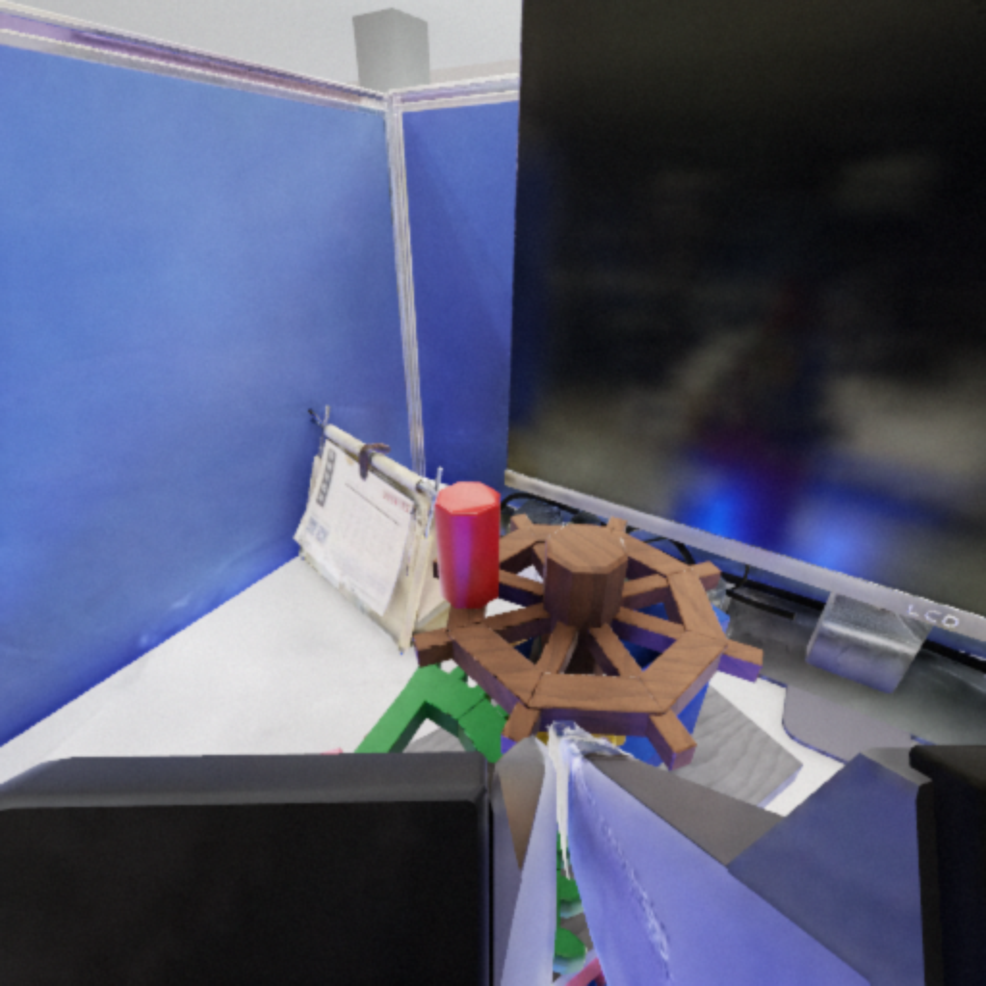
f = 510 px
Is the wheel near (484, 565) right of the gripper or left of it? left
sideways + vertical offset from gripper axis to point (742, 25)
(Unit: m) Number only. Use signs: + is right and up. (+0.114, +0.292)
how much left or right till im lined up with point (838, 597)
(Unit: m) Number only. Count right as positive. +0.262
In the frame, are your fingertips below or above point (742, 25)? below
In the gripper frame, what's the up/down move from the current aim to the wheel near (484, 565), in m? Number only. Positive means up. +0.035
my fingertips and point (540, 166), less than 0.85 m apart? yes
